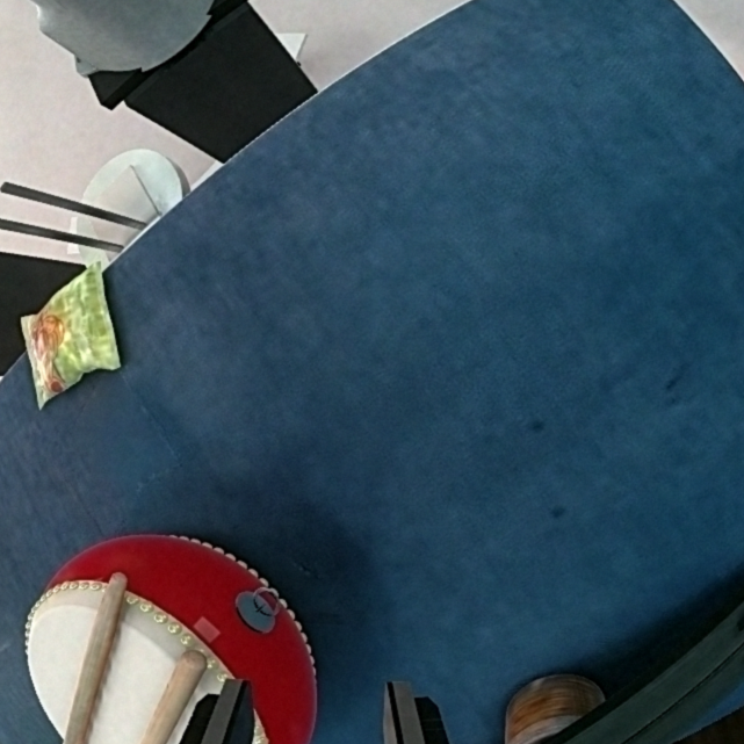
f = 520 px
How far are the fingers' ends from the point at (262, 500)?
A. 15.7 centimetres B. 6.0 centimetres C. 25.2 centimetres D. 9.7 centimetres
C
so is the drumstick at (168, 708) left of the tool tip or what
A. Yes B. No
A
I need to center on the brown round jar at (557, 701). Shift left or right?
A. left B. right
B
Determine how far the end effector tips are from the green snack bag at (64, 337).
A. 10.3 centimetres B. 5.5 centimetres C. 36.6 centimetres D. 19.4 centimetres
C
